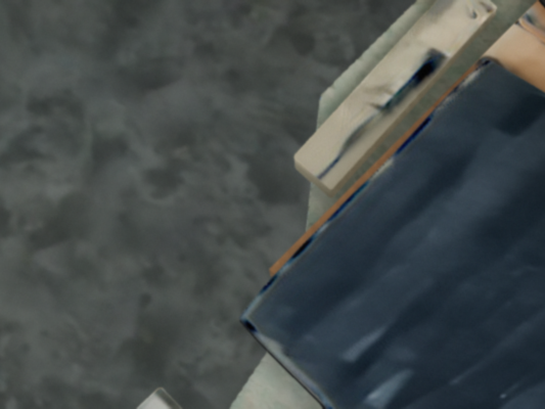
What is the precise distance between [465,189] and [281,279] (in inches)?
4.49

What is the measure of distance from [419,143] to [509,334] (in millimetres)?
125

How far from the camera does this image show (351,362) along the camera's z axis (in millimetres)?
1041

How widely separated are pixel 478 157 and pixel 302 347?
0.481ft

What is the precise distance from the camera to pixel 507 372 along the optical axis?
1030mm

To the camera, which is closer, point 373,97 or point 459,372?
point 459,372

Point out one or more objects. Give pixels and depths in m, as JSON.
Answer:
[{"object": "pale wood offcut", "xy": [383, 106], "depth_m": 1.119}]

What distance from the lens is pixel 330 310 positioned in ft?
3.467

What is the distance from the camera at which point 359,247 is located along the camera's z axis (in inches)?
42.07

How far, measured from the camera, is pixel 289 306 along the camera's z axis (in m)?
1.061

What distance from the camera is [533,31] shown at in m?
1.116

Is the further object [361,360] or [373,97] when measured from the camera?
[373,97]

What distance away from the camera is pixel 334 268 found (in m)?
1.066

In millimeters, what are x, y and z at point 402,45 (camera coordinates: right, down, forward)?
(76, -93, 1130)

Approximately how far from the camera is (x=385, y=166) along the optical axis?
108.6cm

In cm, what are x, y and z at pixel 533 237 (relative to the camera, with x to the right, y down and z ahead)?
(14.3, 1.8, 105.6)

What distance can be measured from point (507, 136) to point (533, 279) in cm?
8.8

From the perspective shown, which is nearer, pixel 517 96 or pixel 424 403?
pixel 424 403
